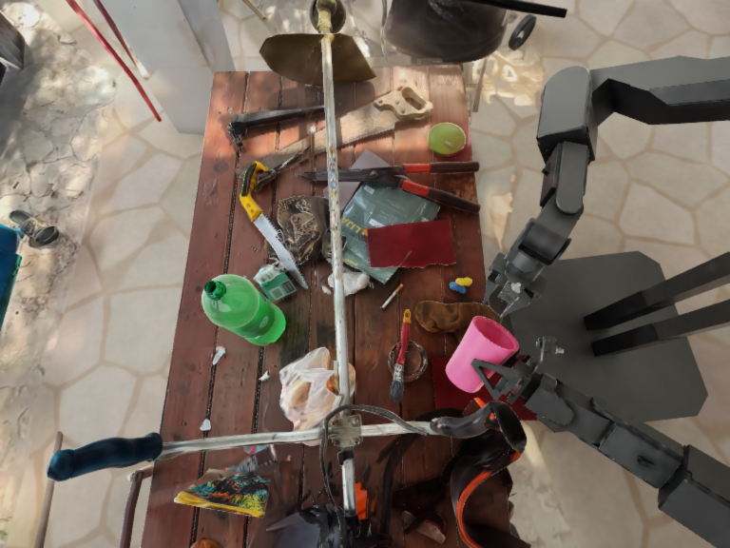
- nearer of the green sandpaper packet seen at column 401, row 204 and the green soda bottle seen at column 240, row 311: green soda bottle
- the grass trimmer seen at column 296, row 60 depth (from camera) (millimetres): 1159
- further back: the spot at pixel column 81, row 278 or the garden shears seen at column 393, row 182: spot at pixel column 81, row 278
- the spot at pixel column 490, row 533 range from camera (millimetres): 804
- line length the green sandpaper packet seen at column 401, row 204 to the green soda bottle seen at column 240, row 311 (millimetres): 536
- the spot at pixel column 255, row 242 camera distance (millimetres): 1060
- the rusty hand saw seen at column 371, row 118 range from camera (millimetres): 1147
